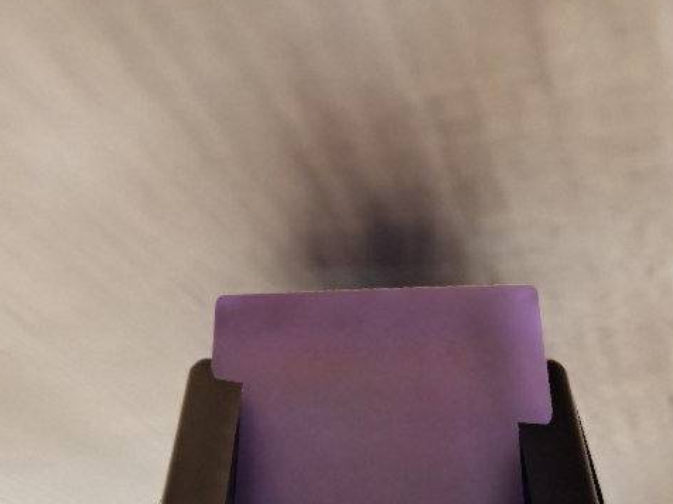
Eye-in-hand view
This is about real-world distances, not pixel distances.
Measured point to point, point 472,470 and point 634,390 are 0.08m apart.
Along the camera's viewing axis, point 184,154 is 0.12m out.
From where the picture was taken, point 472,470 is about 0.10m away.
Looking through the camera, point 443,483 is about 0.10m away.
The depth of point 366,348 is 0.11m.
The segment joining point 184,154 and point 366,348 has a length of 0.03m.
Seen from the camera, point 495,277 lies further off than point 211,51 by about 0.04m.
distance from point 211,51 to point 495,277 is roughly 0.06m
